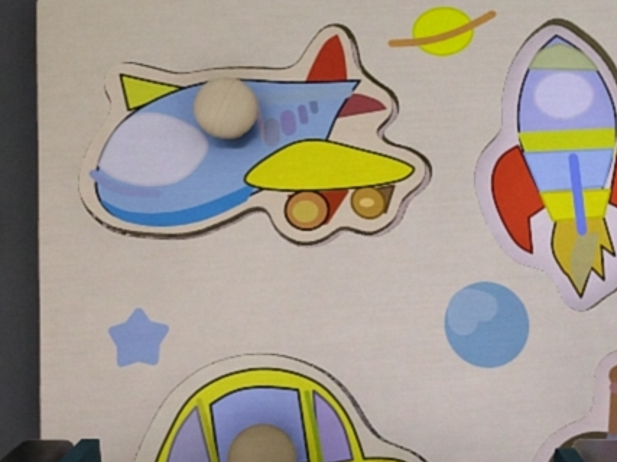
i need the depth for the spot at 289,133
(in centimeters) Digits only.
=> 15.5
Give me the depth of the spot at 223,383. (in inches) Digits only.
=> 5.5
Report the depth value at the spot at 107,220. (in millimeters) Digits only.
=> 150
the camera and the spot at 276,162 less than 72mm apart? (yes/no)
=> no
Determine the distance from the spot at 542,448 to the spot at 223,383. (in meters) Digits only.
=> 0.071
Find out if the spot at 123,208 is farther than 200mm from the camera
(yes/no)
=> no
